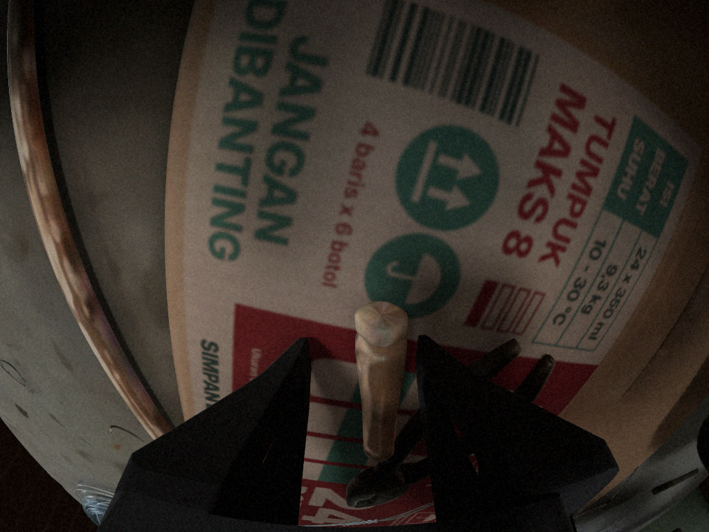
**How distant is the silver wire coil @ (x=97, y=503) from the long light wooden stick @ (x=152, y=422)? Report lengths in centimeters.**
That's roughly 30.5cm.

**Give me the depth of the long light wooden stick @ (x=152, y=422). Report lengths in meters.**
Depth: 0.145m.

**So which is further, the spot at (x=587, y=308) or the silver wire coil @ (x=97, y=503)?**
It would be the silver wire coil @ (x=97, y=503).

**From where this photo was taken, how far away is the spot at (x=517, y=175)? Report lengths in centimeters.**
9.0cm or so.

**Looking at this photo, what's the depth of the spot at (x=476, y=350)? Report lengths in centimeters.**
Depth: 12.2cm.

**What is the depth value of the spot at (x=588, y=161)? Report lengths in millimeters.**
That's 87mm.

